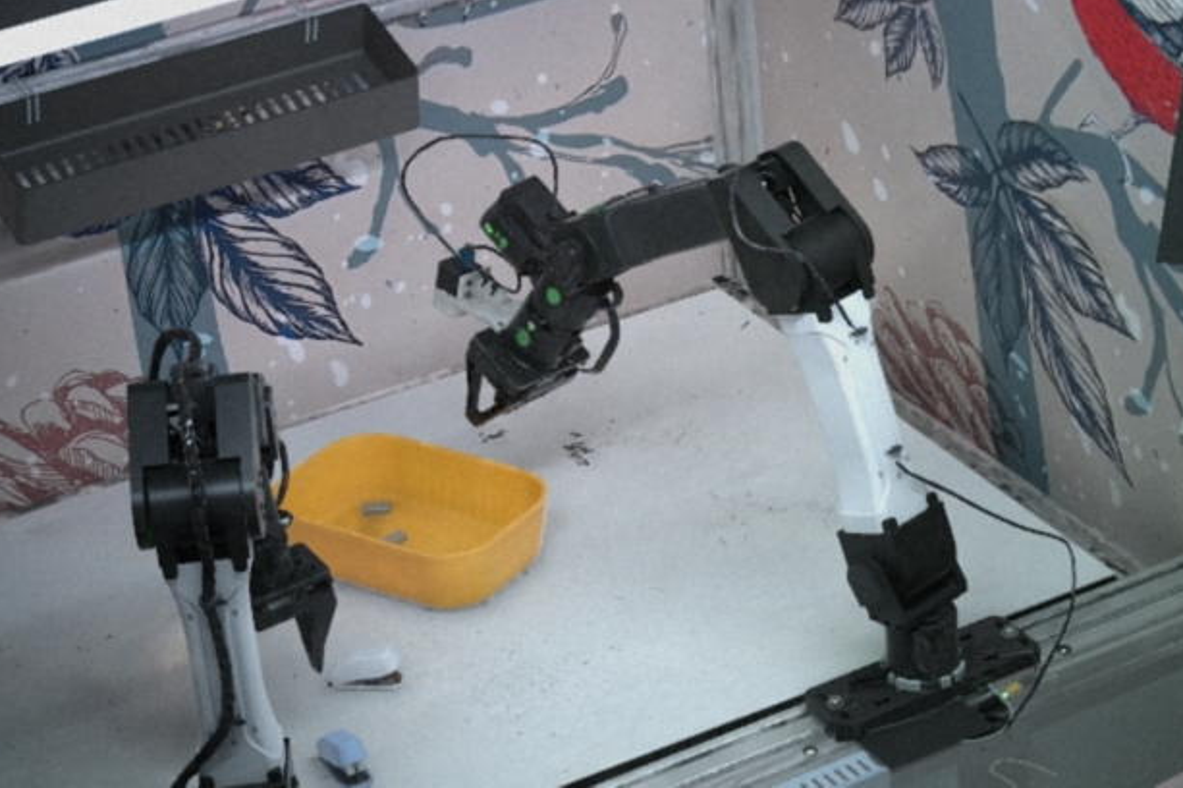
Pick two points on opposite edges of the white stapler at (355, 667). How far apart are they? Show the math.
Physical span ~ 5.6 cm
Edge pixels: (331, 667), (397, 667)
Span in the image = 397 - 331 = 66 px
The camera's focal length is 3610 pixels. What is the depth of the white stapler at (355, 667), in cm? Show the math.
Depth = focal length * physical span / span in the image = 3610 * 5.6 / 66 = 306.3 cm
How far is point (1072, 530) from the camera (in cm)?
333.4
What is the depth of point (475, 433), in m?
3.493
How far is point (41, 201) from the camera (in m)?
3.153
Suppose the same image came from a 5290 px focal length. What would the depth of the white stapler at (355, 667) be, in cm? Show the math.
Depth = focal length * physical span / span in the image = 5290 * 5.6 / 66 = 448.8 cm
